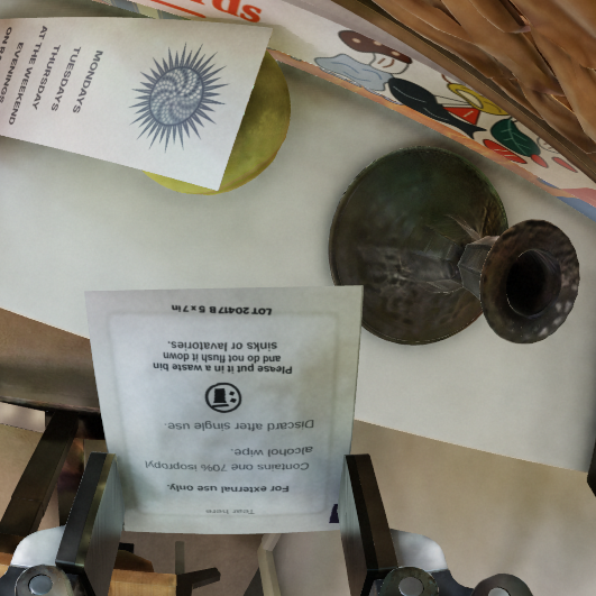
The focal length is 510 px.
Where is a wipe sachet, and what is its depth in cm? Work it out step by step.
Position in the image: (257, 407)
Endpoints: (101, 413), (354, 408)
Apparent size = √((354 - 101)² + (413 - 408)²) = 253 px
True size ≈ 6.4 cm
Depth = focal length · true size / apparent size = 510 · 6.4 / 253 = 12.9 cm
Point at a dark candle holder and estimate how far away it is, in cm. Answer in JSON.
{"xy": [439, 271], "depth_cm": 19.3}
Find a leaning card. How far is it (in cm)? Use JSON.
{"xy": [135, 83], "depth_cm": 15.2}
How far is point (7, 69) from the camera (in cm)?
18.0
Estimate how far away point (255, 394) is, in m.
0.119
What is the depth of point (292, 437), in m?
0.123
